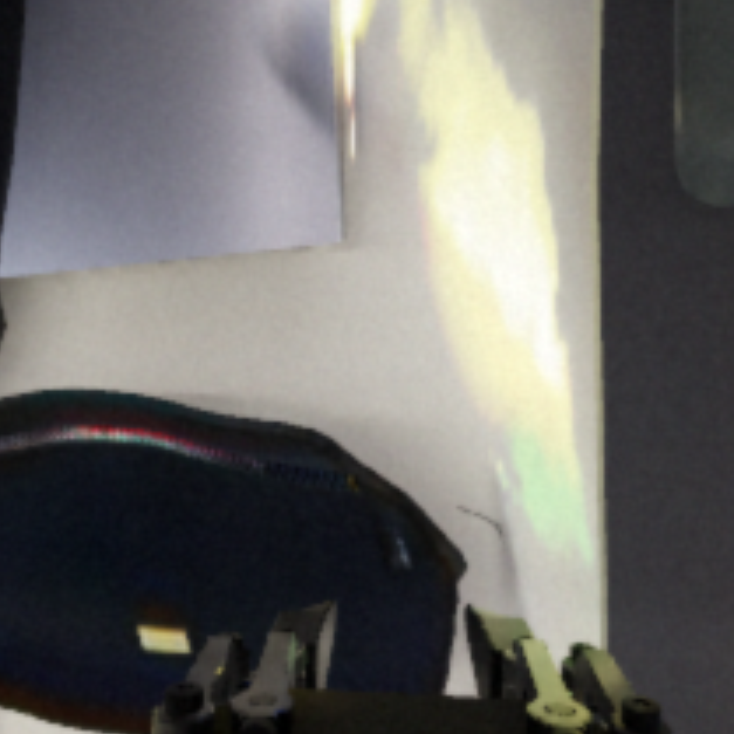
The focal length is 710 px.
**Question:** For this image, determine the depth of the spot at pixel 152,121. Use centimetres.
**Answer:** 33.6 centimetres

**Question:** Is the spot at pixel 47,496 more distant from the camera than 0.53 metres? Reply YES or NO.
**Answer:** NO

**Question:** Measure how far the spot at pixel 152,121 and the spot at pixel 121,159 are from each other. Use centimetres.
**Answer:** 2.4 centimetres

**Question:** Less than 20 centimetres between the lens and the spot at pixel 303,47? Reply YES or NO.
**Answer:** NO

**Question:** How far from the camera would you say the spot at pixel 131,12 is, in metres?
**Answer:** 0.342 metres

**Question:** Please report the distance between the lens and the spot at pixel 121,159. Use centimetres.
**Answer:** 34.2 centimetres

